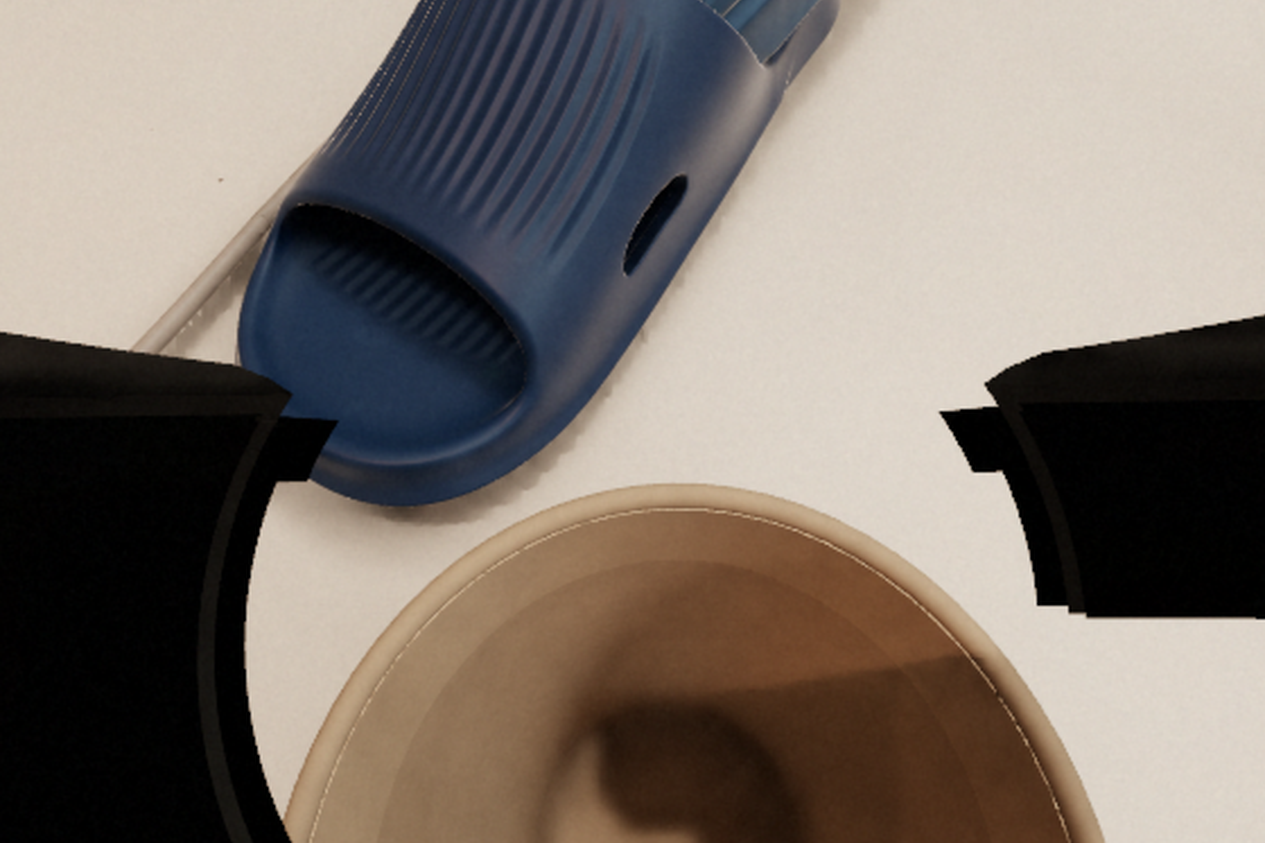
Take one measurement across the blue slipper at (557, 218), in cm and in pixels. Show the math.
True size: about 10.1 cm
Opposite edges: (362, 90), (666, 290)
Size in the image = sqrt((666 - 362)^2 + (290 - 90)^2) = 364 px
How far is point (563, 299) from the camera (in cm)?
17.9
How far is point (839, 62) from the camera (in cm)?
28.9
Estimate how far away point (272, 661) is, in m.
0.180
